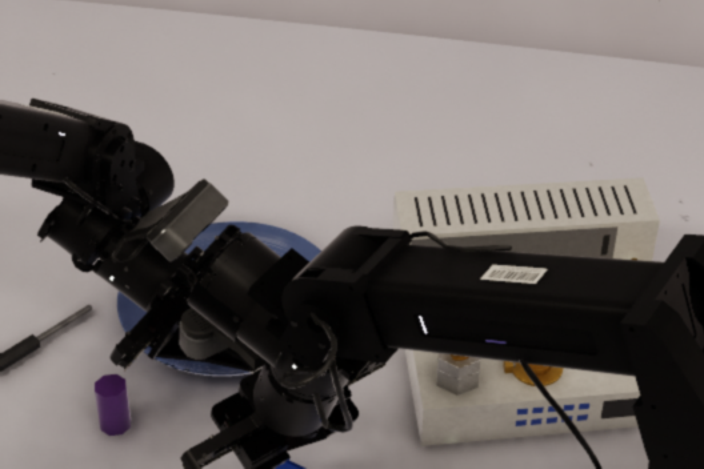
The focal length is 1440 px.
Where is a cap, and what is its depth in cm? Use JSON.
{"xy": [111, 393], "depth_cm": 114.0}
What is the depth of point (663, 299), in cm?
76.3
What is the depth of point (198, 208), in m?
1.130
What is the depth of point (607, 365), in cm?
79.1
